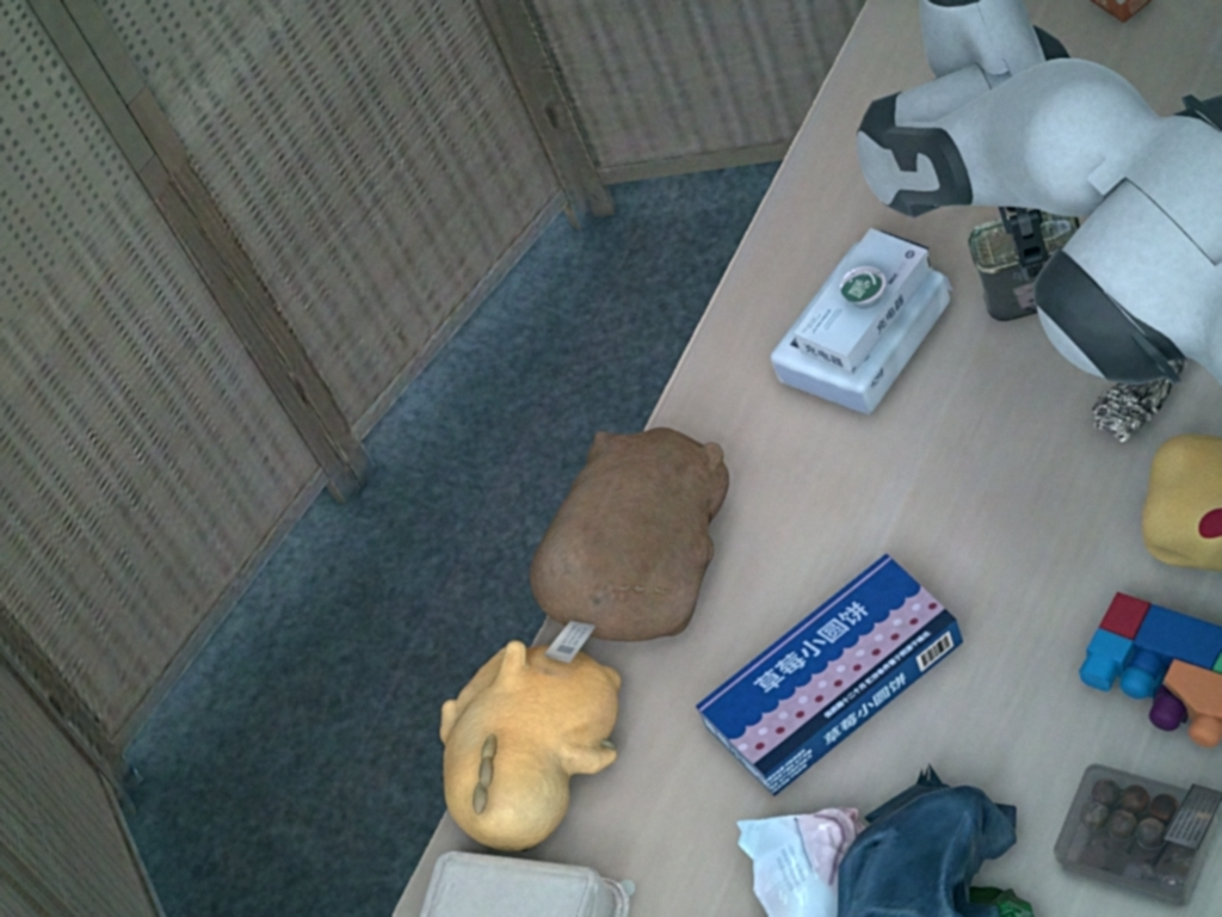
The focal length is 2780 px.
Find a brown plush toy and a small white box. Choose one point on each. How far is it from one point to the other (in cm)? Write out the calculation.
Brown plush toy: pixel (660, 551), depth ≈ 240.1 cm
Small white box: pixel (845, 340), depth ≈ 249.9 cm
Offset across the image ≈ 25.1 cm
Depth offset = 249.9 - 240.1 = 9.8 cm
Total distance = √(offset across the image² + depth offset²) = √(25.1² + 9.8²) = 26.9 cm
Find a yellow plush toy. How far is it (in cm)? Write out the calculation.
Location: (531, 718)
Edge pixels: (453, 819), (593, 659)
Apparent span = √((593 - 453)² + (819 - 659)²) = 213 px
Real span ≈ 18.8 cm
Distance = focal length × real span / apparent span = 2780 × 18.8 / 213 = 245.4 cm
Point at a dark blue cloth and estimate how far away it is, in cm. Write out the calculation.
Location: (926, 843)
Edge pixels: (854, 839), (1016, 839)
Apparent span = 1016 - 854 = 162 px
Real span ≈ 13.2 cm
Distance = focal length × real span / apparent span = 2780 × 13.2 / 162 = 226.5 cm
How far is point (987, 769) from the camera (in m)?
2.313
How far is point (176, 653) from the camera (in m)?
3.407
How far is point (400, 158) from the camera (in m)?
3.389
